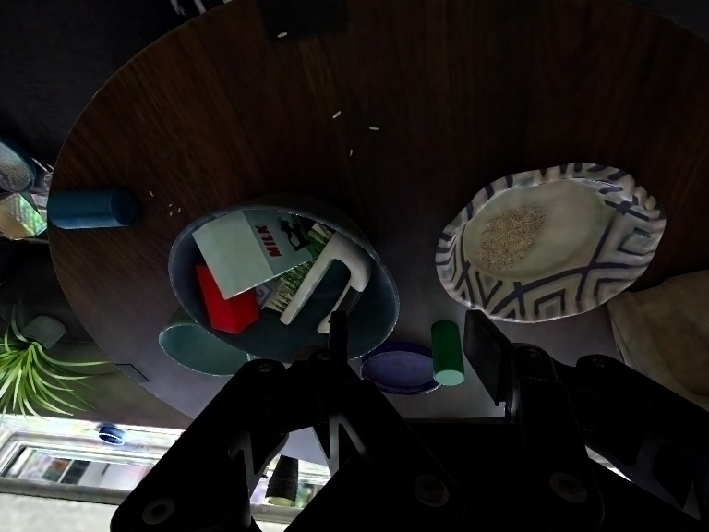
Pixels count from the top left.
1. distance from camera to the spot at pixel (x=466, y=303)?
The spot at pixel (x=466, y=303) has a depth from the camera of 0.305 m.
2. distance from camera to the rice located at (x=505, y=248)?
The rice located at (x=505, y=248) has a depth from the camera of 0.300 m.
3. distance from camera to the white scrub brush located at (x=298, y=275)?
The white scrub brush located at (x=298, y=275) has a depth from the camera of 0.309 m.
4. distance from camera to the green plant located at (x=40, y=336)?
The green plant located at (x=40, y=336) has a depth from the camera of 1.206 m.
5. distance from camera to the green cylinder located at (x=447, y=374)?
The green cylinder located at (x=447, y=374) has a depth from the camera of 0.341 m.
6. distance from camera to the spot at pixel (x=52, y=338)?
The spot at pixel (x=52, y=338) has a depth from the camera of 1.244 m.
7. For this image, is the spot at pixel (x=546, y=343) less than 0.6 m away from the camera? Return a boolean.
True
